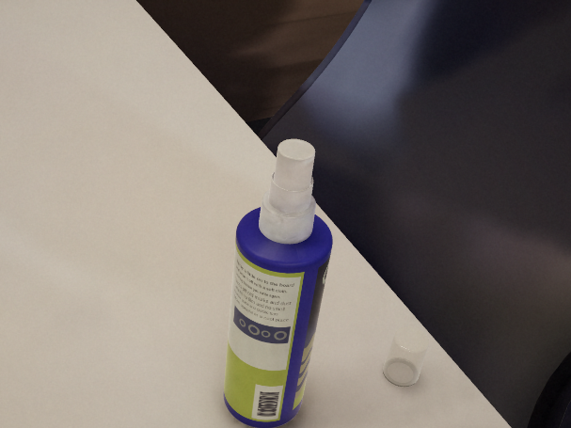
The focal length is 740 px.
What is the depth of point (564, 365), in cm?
60.3
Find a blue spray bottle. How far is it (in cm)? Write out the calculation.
Position in the image: (271, 347)
Edge pixels: (229, 313), (316, 325)
Size in the image = √((316 − 229)² + (325 − 313)²) = 88 px
Physical size ≈ 4.9 cm
Depth = focal length × physical size ÷ size in the image = 740 × 4.9 ÷ 88 = 41.2 cm
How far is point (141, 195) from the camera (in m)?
0.620
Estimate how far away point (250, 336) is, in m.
0.405
